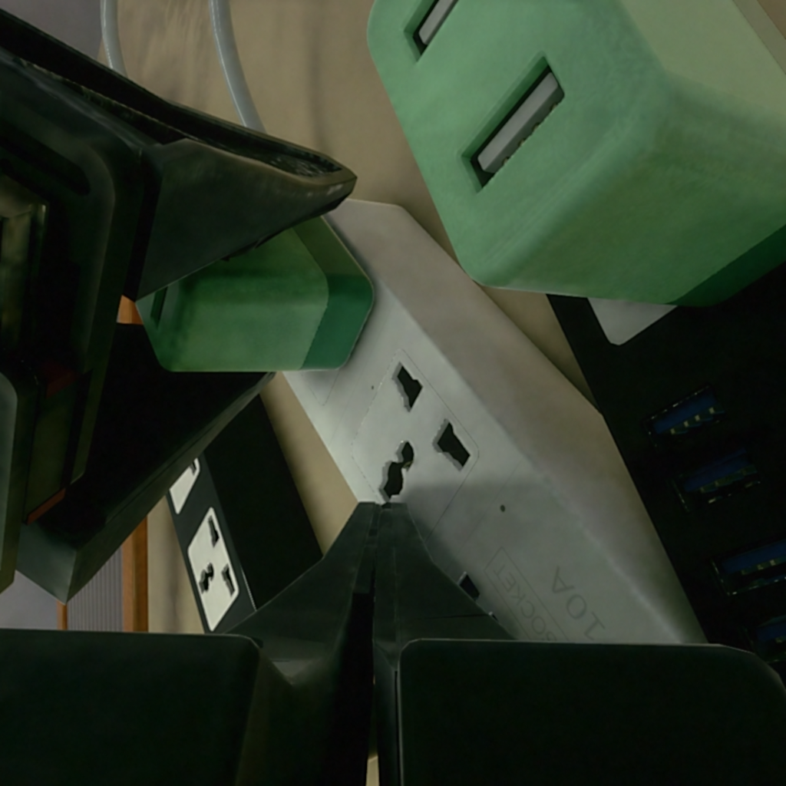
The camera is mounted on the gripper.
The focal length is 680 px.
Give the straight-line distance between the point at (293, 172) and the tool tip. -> roughly 2.8 inches
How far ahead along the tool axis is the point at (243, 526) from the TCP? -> roughly 1.7 inches
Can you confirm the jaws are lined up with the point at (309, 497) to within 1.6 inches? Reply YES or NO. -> NO
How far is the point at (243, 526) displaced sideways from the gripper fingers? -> left 2.0 inches
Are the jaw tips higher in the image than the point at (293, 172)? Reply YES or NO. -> NO
